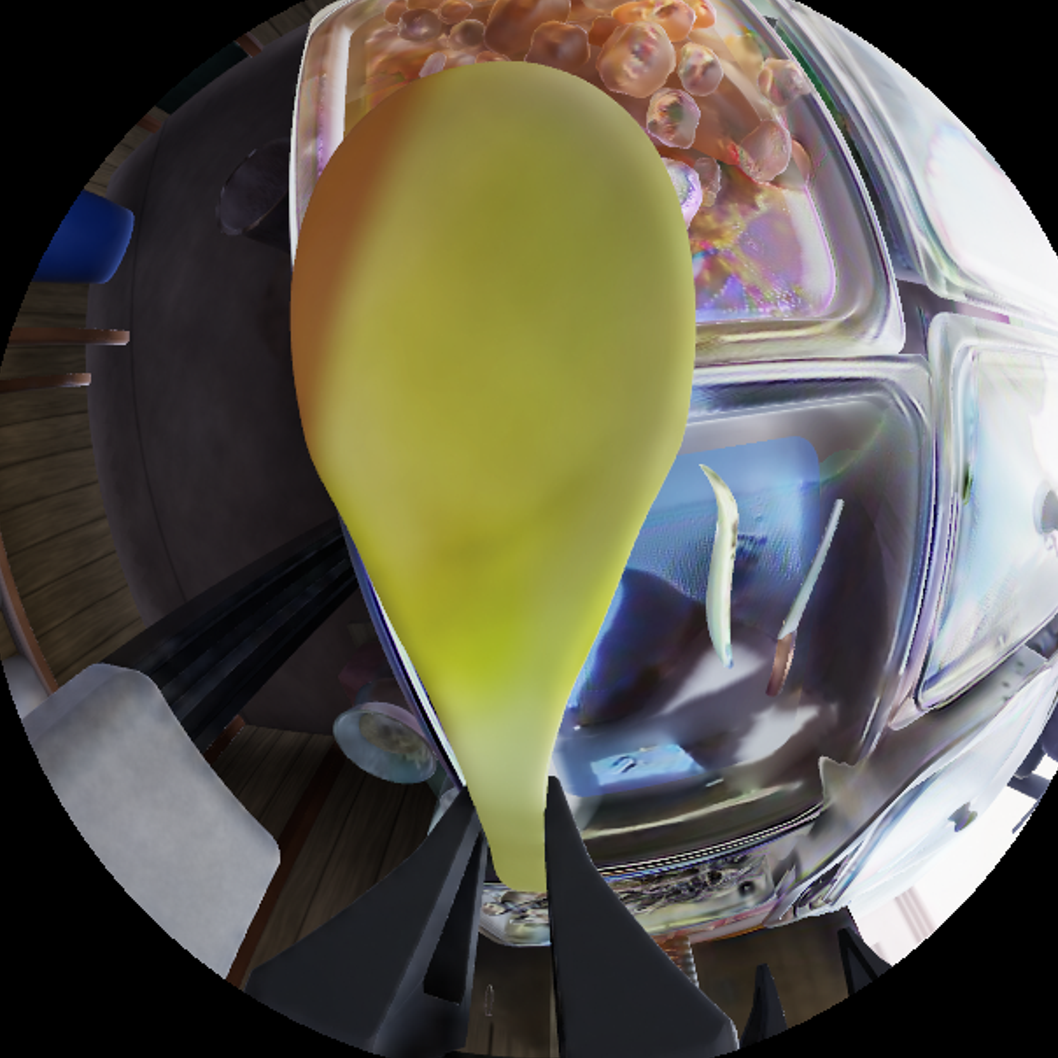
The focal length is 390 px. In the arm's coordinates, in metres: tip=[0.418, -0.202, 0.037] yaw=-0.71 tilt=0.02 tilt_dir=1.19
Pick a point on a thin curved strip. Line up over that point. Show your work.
Thin curved strip: pixel (720, 547)
Going straight down, the gripper lands at: (534, 592)
Gap right in the image ≈ 0.097 m
Gap up in the image ≈ 0.027 m
Image right, in the arm's axes = (cos(yaw), sin(yaw)) = (cos(-0.71), sin(-0.71)) = (0.758, -0.652)
Image up, in the arm's axes = (-sin(yaw), cos(yaw)) = (0.652, 0.758)
Move = gap right · image right + gap up · image up = 0.097 · (0.758, -0.652) + 0.027 · (0.652, 0.758) = (0.091, -0.043) m
New position = tip + move = (0.418, -0.202) + (0.091, -0.043) = (0.509, -0.245) m
Distance to move = √(0.091² + (-0.043)²) = 0.101 m
Lined up before moving (within 0.02 m)? 0.101 ≥ 0.02, so no
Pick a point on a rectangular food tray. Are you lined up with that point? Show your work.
Rectangular food tray: pixel (948, 337)
Going straight down, the gripper lands at: (534, 592)
Gap right in the image ≈ 0.202 m
Gap up in the image ≈ 0.149 m
Image right, in the arm's axes = (cos(yaw), sin(yaw)) = (cos(-0.71), sin(-0.71)) = (0.758, -0.652)
Image up, in the arm's axes = (-sin(yaw), cos(yaw)) = (0.652, 0.758)
Move = gap right · image right + gap up · image up = 0.202 · (0.758, -0.652) + 0.149 · (0.652, 0.758) = (0.250, -0.019) m
New position = tip + move = (0.418, -0.202) + (0.250, -0.019) = (0.668, -0.221) m
Distance to move = √(0.250² + (-0.019)²) = 0.251 m
Lined up (within 0.02 m)? 0.251 ≥ 0.02, so no
